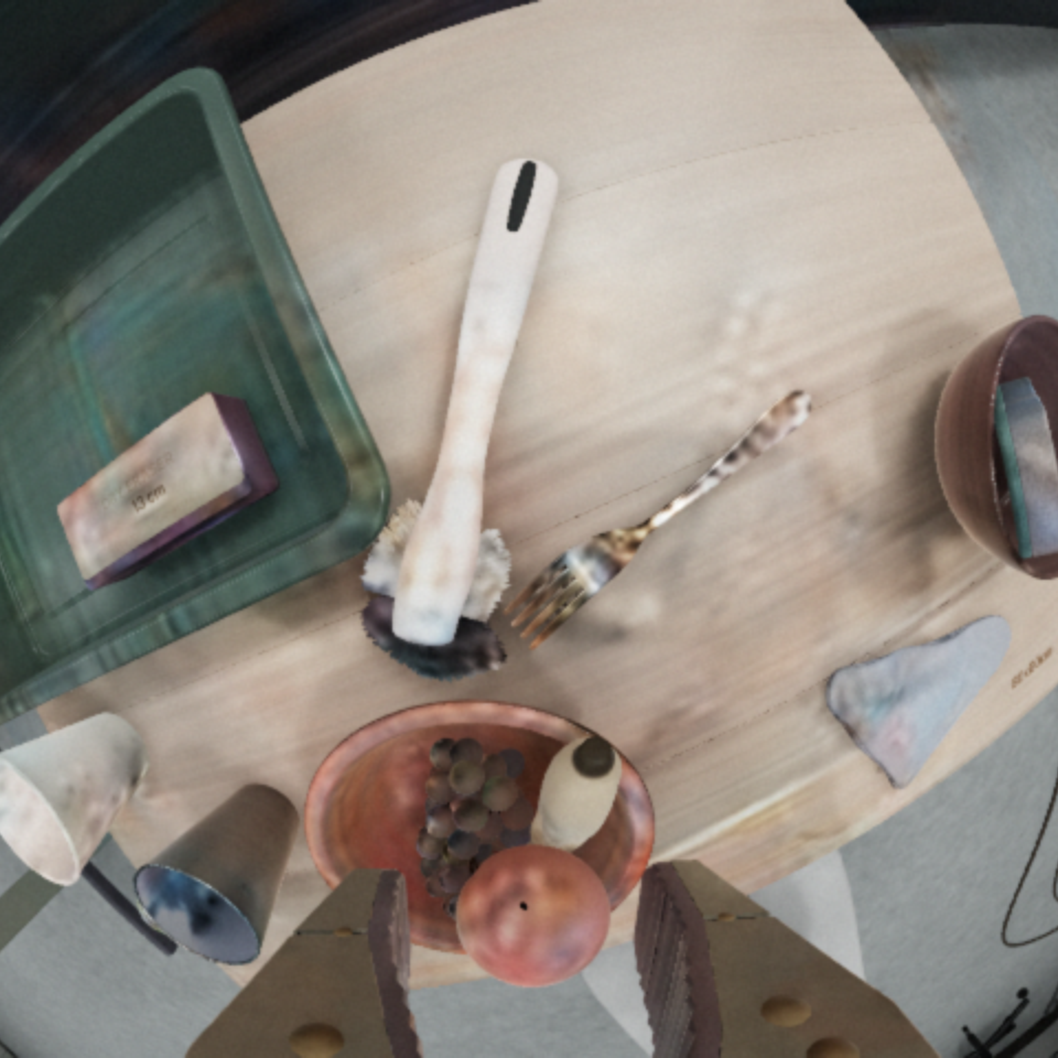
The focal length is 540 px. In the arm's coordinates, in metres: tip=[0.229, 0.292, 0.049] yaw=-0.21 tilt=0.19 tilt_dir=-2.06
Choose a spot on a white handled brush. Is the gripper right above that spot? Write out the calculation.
White handled brush: at (437, 567)
Spot straight below the gripper: (523, 719)
Gap right in the image ≈ -0.038 m
Gap up in the image ≈ 0.056 m
Image right, in the arm's axes = (cos(yaw), sin(yaw)) = (cos(-0.21), sin(-0.21)) = (0.978, -0.208)
Image up, in the arm's axes = (-sin(yaw), cos(yaw)) = (0.208, 0.978)
Move = gap right × image right + gap up × image up = -0.038 × (0.978, -0.208) + 0.056 × (0.208, 0.978) = (-0.026, 0.063) m
Goal = tip + move = (0.229, 0.292) + (-0.026, 0.063) = (0.203, 0.355) m
Distance to move = √((-0.026)² + 0.063²) = 0.068 m
Lined up (within 0.02 m)? 0.068 ≥ 0.02, so no
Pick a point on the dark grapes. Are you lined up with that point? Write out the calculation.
Dark grapes: at (494, 814)
Spot straight below the gripper: (523, 719)
Gap right in the image ≈ -0.012 m
Gap up in the image ≈ -0.064 m
Image right, in the arm's axes = (cos(yaw), sin(yaw)) = (cos(-0.21), sin(-0.21)) = (0.978, -0.208)
Image up, in the arm's axes = (-sin(yaw), cos(yaw)) = (0.208, 0.978)
Move = gap right × image right + gap up × image up = -0.012 × (0.978, -0.208) + (-0.064) × (0.208, 0.978) = (-0.025, -0.060) m
Goal = tip + move = (0.229, 0.292) + (-0.025, -0.060) = (0.204, 0.232) m
Distance to move = √((-0.025)² + (-0.060)²) = 0.065 m
Lined up (within 0.02 m)? 0.065 ≥ 0.02, so no
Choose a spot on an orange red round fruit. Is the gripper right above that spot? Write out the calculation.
Orange red round fruit: at (549, 942)
Spot straight below the gripper: (523, 719)
Gap right in the image ≈ 0.013 m
Gap up in the image ≈ -0.084 m
Image right, in the arm's axes = (cos(yaw), sin(yaw)) = (cos(-0.21), sin(-0.21)) = (0.978, -0.208)
Image up, in the arm's axes = (-sin(yaw), cos(yaw)) = (0.208, 0.978)
Move = gap right × image right + gap up × image up = 0.013 × (0.978, -0.208) + (-0.084) × (0.208, 0.978) = (-0.005, -0.085) m
Goal = tip + move = (0.229, 0.292) + (-0.005, -0.085) = (0.224, 0.207) m
Distance to move = √((-0.005)² + (-0.085)²) = 0.085 m
Lined up (within 0.02 m)? 0.085 ≥ 0.02, so no
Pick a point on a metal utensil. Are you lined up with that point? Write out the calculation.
Metal utensil: at (596, 574)
Spot straight below the gripper: (523, 719)
Gap right in the image ≈ 0.036 m
Gap up in the image ≈ 0.046 m
Image right, in the arm's axes = (cos(yaw), sin(yaw)) = (cos(-0.21), sin(-0.21)) = (0.978, -0.208)
Image up, in the arm's axes = (-sin(yaw), cos(yaw)) = (0.208, 0.978)
Move = gap right × image right + gap up × image up = 0.036 × (0.978, -0.208) + 0.046 × (0.208, 0.978) = (0.045, 0.037) m
Goal = tip + move = (0.229, 0.292) + (0.045, 0.037) = (0.274, 0.329) m
Distance to move = √(0.045² + 0.037²) = 0.058 m
Lined up (within 0.02 m)? 0.058 ≥ 0.02, so no
